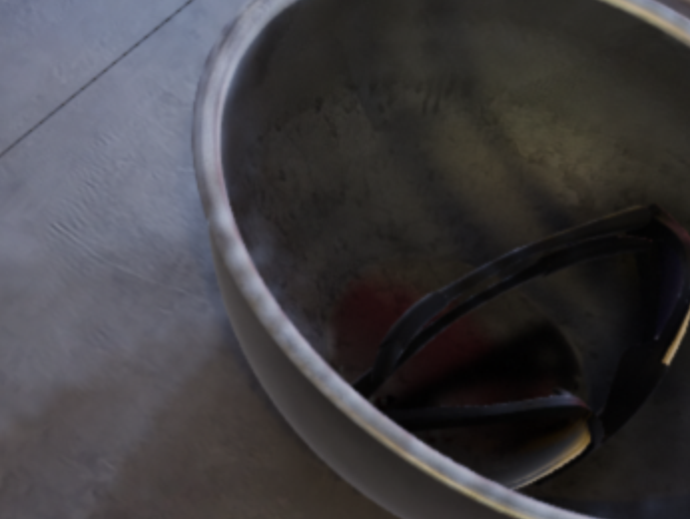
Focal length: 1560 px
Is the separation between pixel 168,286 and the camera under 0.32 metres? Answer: no
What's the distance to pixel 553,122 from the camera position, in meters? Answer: about 0.488 metres
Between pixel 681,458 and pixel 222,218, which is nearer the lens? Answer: pixel 222,218
